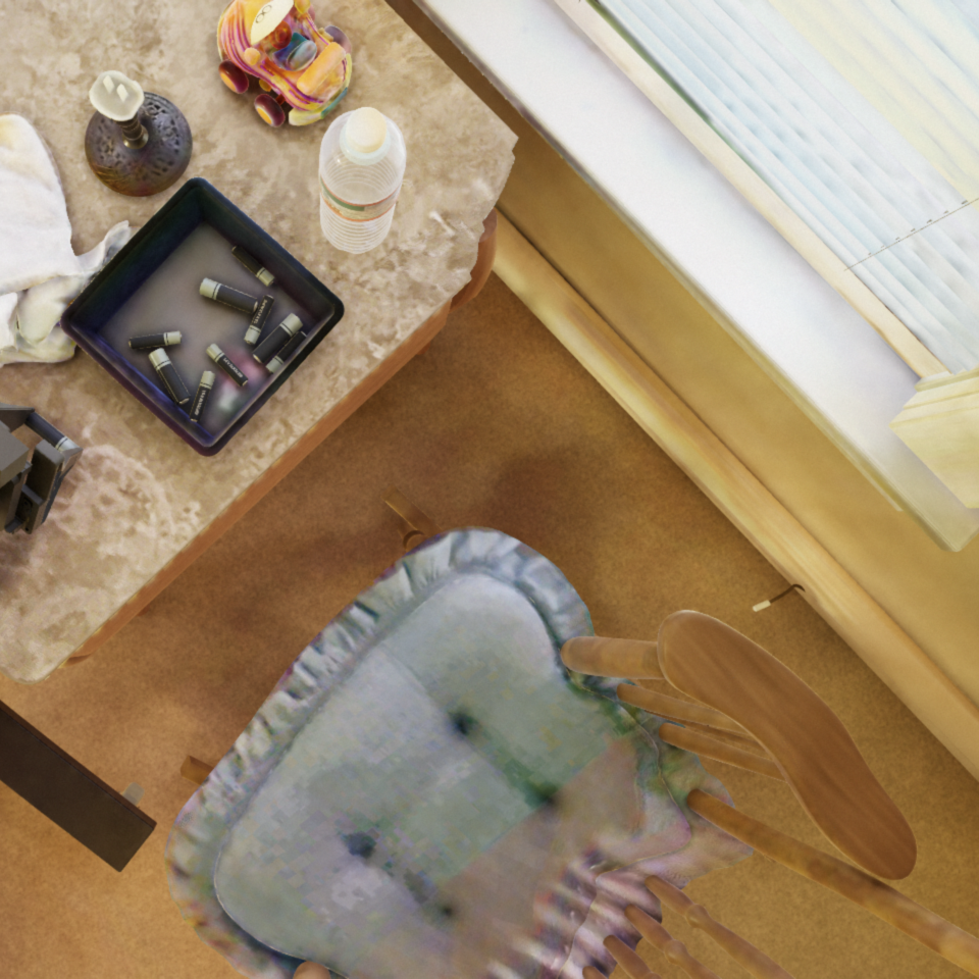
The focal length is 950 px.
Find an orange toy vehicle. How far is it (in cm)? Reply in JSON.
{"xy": [314, 63], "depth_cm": 78.1}
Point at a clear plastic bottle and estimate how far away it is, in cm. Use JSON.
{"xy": [366, 220], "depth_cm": 73.8}
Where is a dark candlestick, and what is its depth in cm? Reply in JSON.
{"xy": [143, 140], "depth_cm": 81.4}
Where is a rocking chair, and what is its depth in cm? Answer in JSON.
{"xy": [804, 746], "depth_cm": 70.9}
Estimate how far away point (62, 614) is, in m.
0.810
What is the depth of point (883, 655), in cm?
133.2
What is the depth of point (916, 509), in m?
0.879
